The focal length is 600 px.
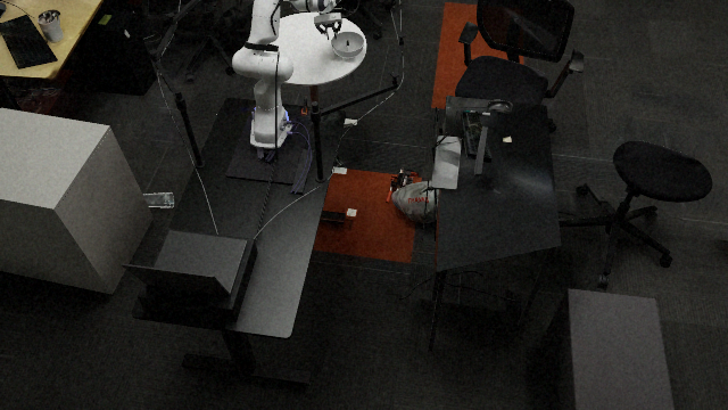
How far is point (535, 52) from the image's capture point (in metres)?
3.490

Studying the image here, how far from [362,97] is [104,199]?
4.571 ft

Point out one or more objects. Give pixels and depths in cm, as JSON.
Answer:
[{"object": "bowl", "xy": [357, 43], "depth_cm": 317.1}, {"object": "office chair", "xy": [493, 82], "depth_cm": 341.5}]

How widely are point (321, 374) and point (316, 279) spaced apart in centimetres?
51.8

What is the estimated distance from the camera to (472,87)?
3.402m

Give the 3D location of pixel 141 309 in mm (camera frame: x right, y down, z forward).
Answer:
(-817, 382, 2214)

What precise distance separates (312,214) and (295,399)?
2.958 feet

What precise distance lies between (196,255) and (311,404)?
3.187ft

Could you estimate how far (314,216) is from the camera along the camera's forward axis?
8.140 feet

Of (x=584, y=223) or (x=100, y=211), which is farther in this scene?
(x=584, y=223)

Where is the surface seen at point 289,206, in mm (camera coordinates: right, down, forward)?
(-311, 7, 2514)

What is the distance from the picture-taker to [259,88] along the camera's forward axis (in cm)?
254.1

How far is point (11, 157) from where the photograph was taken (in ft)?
8.865

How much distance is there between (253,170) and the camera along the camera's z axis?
262.0 cm

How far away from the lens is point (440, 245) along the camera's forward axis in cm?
239.0

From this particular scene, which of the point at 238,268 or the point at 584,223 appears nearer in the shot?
the point at 238,268

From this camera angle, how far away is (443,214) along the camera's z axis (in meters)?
2.484

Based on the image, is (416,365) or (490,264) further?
(490,264)
